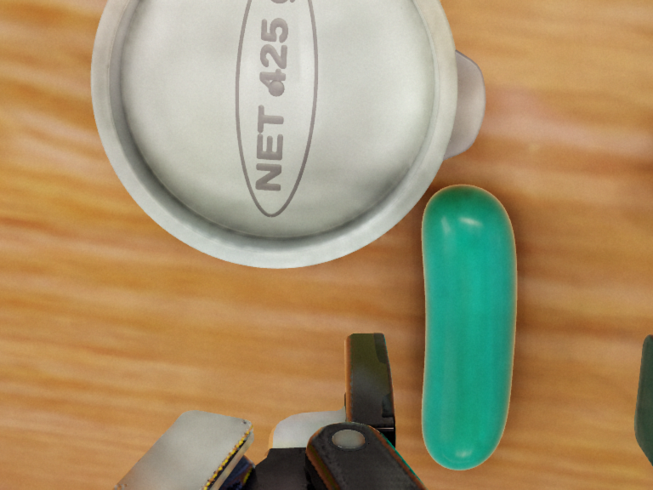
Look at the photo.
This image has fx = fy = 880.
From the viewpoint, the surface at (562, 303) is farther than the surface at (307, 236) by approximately 54 millimetres.
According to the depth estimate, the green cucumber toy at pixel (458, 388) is 210 millimetres from the camera.
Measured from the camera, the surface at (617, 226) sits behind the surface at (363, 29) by 59 millimetres.
